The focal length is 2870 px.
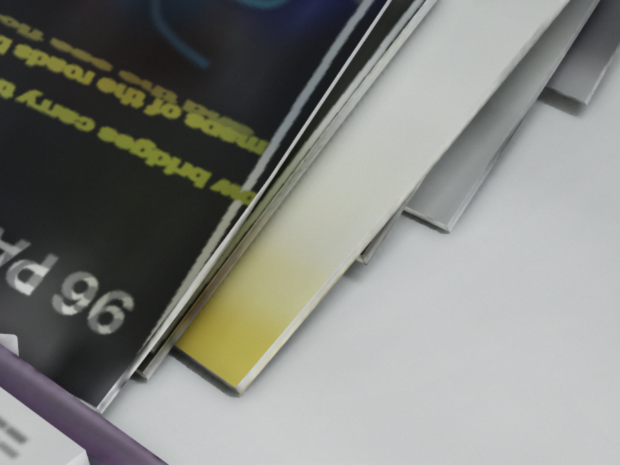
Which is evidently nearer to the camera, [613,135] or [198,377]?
[198,377]

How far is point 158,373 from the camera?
29.33 inches

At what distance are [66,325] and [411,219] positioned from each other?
0.103m

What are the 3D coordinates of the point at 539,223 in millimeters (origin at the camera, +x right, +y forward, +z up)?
(62, 777, 2)

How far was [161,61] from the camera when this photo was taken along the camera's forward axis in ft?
2.543

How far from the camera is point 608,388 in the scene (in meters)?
0.737

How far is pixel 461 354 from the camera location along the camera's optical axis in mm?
746

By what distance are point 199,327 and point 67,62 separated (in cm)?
8.9

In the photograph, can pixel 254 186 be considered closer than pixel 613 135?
Yes

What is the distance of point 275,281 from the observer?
74.6cm

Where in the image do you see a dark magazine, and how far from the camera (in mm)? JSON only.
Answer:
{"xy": [353, 84], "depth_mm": 758}

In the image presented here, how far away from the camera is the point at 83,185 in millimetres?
762

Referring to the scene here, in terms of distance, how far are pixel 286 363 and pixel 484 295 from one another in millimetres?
57

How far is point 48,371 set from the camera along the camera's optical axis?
0.732 metres

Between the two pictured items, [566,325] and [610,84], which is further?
[610,84]

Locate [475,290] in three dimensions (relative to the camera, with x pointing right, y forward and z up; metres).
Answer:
(0.044, 0.761, -0.015)

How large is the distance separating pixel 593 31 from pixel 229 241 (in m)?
0.129

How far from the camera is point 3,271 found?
752 mm
